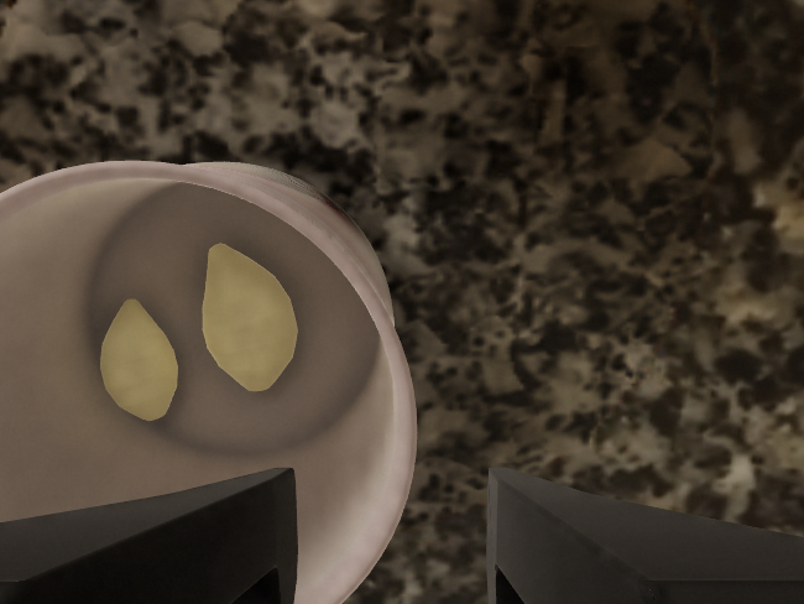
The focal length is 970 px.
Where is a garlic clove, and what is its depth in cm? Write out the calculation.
Location: (267, 324)
Edges: (242, 385), (256, 262)
Apparent size = √((256 − 242)² + (385 − 262)²) = 124 px
True size ≈ 3.2 cm
Distance = focal length × true size / apparent size = 970 × 3.2 / 124 = 25.0 cm
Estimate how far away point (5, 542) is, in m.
0.061
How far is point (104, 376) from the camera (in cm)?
24.9
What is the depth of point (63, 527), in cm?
6.7
